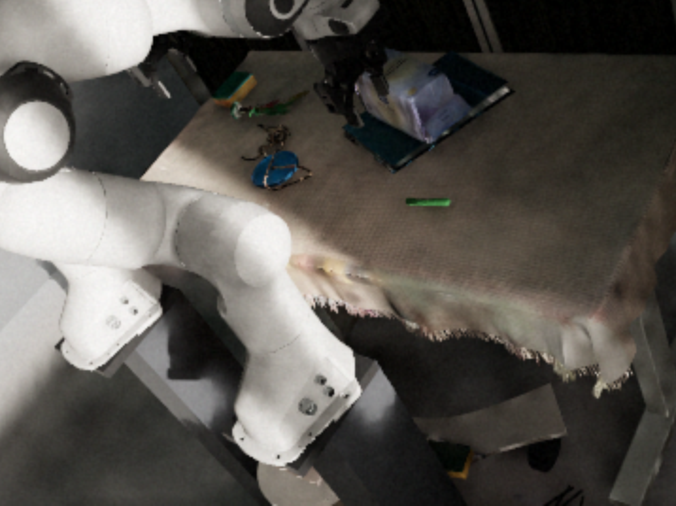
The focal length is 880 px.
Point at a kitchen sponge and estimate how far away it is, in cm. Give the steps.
Pixel: (229, 91)
Endpoints: (219, 105), (249, 73)
Apparent span = √((249 − 219)² + (105 − 73)²) = 44 px
True span ≈ 10.6 cm
Depth = focal length × true span ÷ apparent span = 880 × 10.6 ÷ 44 = 212.0 cm
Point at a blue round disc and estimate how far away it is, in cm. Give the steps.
Pixel: (280, 176)
Endpoints: (253, 181), (298, 158)
Apparent span = √((298 − 253)² + (181 − 158)²) = 51 px
True span ≈ 10.5 cm
Depth = focal length × true span ÷ apparent span = 880 × 10.5 ÷ 51 = 181.2 cm
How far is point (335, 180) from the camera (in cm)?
173.9
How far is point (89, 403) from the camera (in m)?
2.716
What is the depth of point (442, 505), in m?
1.603
